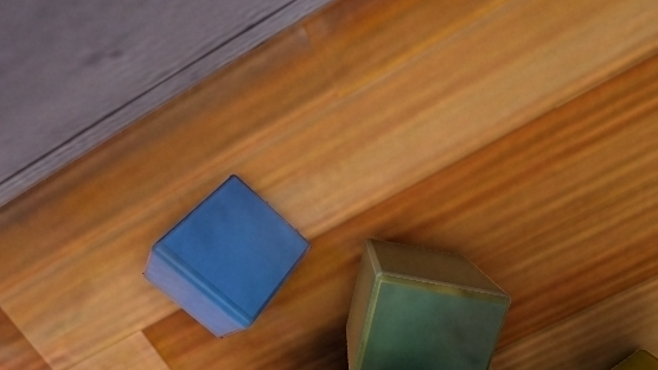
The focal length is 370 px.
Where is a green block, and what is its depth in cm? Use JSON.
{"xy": [434, 350], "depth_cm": 7.9}
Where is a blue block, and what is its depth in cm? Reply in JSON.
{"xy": [237, 262], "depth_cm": 9.1}
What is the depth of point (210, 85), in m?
0.095
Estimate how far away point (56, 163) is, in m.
0.093
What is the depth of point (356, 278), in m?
0.107
